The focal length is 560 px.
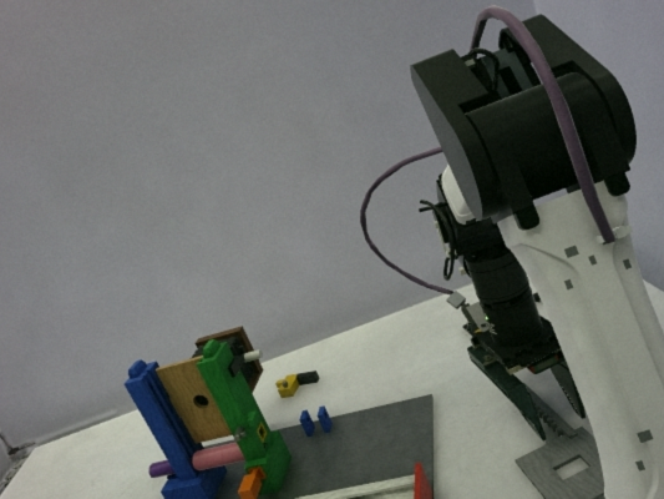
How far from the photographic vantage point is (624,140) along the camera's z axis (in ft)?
0.973

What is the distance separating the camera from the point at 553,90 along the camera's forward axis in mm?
257

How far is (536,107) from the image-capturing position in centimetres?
30.1

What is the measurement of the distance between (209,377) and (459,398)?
325 millimetres

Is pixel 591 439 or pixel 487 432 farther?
pixel 487 432

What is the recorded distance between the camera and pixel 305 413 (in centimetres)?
77.7

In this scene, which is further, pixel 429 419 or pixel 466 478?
pixel 429 419

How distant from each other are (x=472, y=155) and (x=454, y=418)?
493 millimetres

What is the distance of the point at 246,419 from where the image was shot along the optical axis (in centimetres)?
67.6

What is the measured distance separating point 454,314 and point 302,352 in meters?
0.290

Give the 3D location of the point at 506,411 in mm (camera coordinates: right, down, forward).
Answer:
(215, 199, 683)

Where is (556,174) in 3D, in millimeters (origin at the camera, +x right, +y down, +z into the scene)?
(124, -42, 304)

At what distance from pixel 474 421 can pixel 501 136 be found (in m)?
0.483

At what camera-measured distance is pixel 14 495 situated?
3.142ft

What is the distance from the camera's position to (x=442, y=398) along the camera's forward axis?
0.754 meters

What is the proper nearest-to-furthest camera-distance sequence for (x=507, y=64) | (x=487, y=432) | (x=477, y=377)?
(x=507, y=64) < (x=487, y=432) < (x=477, y=377)

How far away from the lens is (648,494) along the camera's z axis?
0.288 metres
